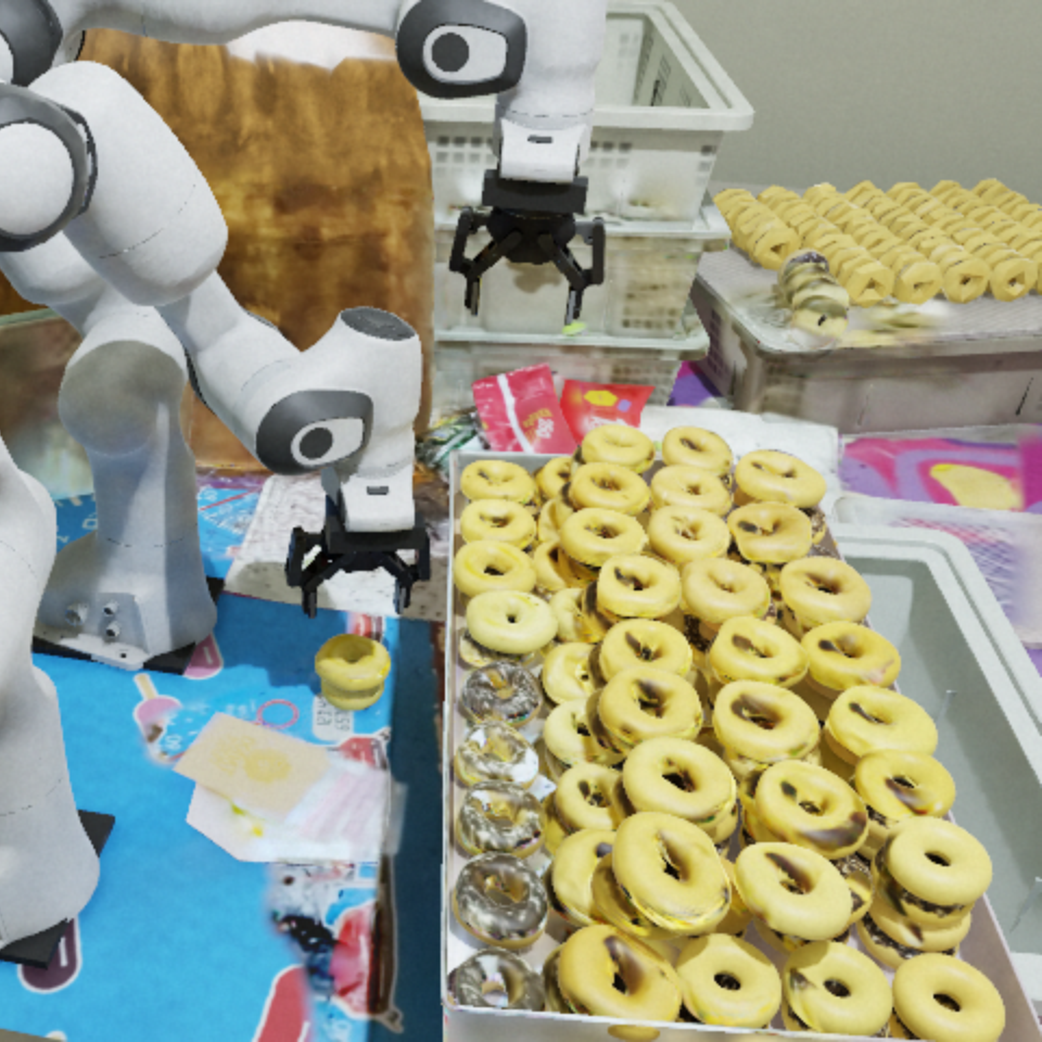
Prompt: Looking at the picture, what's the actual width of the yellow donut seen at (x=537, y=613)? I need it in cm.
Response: 8.2 cm

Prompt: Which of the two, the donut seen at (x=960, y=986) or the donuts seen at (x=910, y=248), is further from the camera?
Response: the donuts

